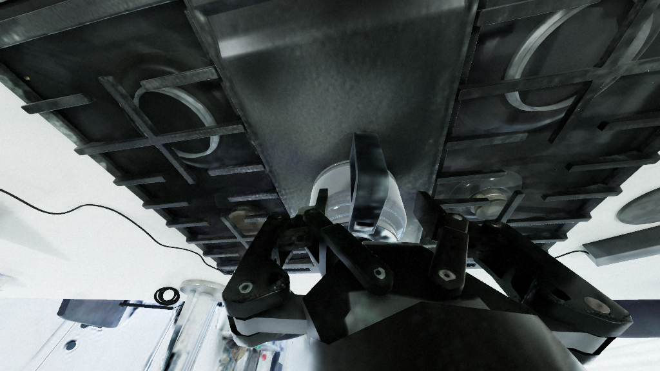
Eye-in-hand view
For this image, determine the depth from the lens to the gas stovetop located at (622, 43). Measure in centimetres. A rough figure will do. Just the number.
16
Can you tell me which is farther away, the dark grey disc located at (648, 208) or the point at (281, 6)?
dark grey disc located at (648, 208)
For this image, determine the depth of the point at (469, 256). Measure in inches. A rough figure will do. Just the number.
16
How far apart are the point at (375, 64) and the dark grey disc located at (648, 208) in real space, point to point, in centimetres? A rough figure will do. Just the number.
53
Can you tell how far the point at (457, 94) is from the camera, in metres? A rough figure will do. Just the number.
0.20
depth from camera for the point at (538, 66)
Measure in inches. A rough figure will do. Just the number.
9
